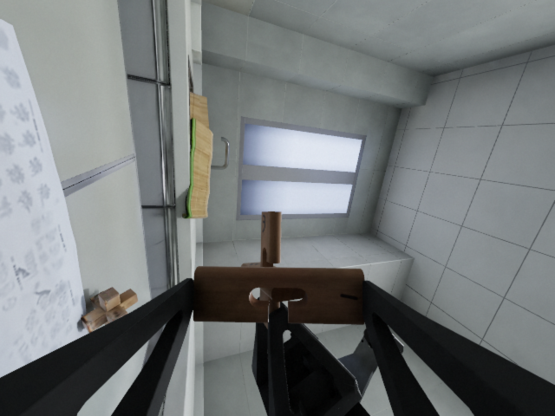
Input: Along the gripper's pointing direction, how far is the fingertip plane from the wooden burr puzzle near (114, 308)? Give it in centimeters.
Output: 14.4
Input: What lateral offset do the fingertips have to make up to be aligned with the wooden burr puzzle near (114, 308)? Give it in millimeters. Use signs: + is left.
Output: +255
